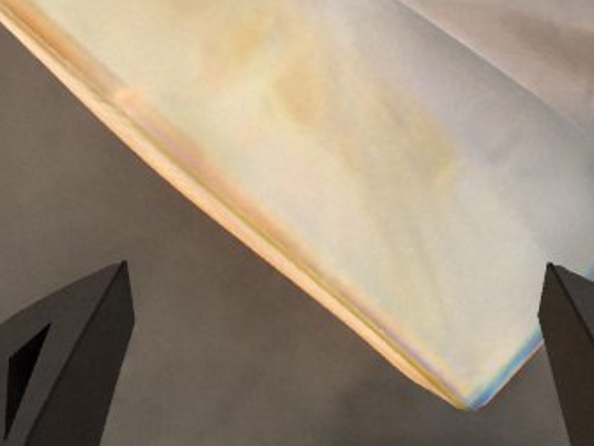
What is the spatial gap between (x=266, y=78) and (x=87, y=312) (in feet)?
0.25

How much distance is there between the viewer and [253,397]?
0.26 m

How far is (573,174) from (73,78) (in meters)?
0.10

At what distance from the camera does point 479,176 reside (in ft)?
0.66

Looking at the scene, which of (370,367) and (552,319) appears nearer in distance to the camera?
(552,319)

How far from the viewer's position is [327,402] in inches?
10.42

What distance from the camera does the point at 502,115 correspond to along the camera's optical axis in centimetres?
19.9

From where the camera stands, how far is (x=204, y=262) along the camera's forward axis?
0.26 meters

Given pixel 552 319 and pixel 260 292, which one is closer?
pixel 552 319

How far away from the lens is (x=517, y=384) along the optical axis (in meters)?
0.27

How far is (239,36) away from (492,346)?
7.5 cm

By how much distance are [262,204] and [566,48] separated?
0.06 m

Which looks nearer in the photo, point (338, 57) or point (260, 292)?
point (338, 57)

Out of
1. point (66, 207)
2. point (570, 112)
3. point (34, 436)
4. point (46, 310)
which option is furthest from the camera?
point (66, 207)

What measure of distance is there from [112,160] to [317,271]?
0.08 meters

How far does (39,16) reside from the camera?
0.647 feet

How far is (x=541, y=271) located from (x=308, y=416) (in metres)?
0.09

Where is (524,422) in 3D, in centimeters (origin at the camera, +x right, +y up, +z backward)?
(5.7, -5.0, -26.7)

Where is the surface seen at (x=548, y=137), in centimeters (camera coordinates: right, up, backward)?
(4.7, 1.6, -20.0)

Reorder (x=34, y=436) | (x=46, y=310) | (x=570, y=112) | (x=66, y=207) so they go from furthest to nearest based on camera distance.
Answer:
(x=66, y=207), (x=570, y=112), (x=46, y=310), (x=34, y=436)

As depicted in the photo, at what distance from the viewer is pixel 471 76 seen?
0.20m

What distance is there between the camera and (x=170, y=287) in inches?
10.33

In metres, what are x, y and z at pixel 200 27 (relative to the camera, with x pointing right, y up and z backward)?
(-0.018, 0.036, -0.197)
